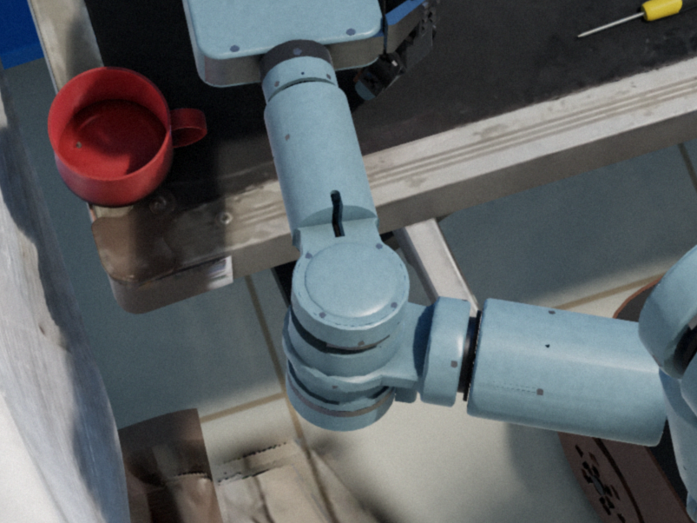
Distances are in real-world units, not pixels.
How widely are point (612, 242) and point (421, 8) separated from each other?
3.009 feet

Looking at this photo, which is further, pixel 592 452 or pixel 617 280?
pixel 617 280

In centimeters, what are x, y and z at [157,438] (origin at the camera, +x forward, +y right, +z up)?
(217.7, -16.9, -15.7)

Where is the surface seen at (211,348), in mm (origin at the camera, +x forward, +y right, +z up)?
(2245, -126, -80)

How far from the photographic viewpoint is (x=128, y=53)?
1556mm

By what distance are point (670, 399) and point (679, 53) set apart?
48.6 cm

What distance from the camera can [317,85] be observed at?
1360 millimetres

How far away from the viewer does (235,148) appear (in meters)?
1.537

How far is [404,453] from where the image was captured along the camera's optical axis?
87.33 inches

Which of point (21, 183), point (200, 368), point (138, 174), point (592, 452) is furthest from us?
point (200, 368)

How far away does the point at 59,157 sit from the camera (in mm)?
1478

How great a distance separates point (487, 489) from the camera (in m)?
2.209

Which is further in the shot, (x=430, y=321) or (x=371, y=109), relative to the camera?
(x=371, y=109)

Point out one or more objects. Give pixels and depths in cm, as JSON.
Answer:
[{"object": "red cup", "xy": [123, 128], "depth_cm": 153.6}]

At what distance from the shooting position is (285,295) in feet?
7.339

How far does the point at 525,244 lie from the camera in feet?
7.498

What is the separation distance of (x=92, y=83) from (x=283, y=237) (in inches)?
5.96

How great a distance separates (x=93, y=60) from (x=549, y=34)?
0.291m
